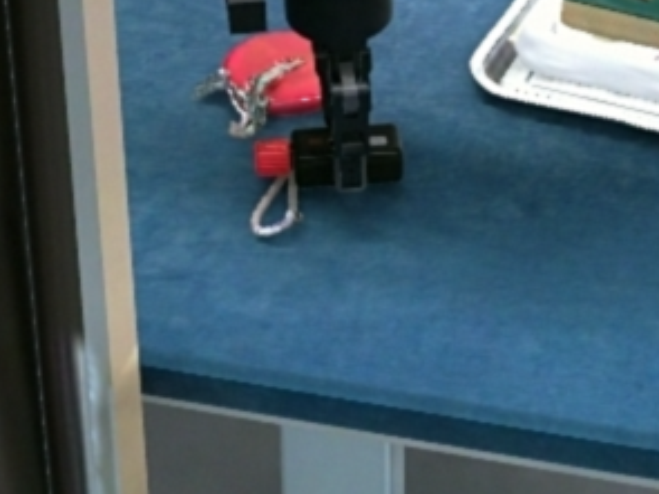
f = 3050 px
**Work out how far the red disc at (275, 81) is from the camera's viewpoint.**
about 2.25m

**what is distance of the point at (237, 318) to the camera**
about 2.06m

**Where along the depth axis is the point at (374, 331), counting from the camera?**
about 2.04m

